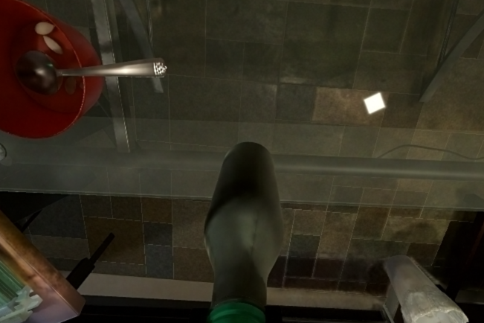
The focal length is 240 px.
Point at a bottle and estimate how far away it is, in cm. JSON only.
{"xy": [231, 228], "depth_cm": 12.5}
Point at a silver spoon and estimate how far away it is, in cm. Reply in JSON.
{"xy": [34, 77], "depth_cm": 24.8}
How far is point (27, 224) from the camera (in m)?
1.017
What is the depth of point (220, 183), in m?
0.168
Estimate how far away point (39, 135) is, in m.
0.224
